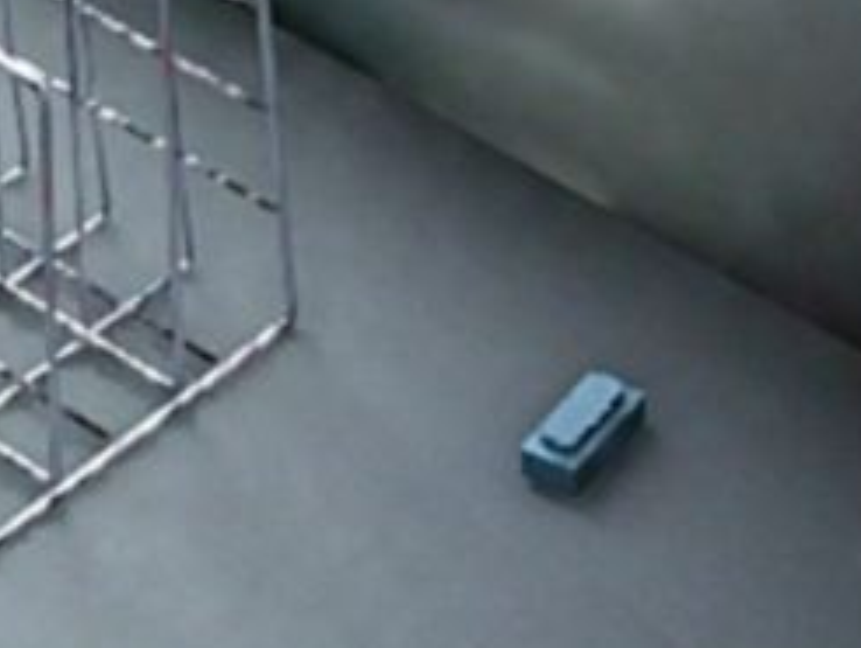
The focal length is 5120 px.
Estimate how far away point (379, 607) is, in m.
1.145
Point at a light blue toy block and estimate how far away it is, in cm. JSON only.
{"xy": [596, 411], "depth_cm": 117.0}
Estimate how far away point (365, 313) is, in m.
1.222
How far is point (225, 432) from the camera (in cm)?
119.3
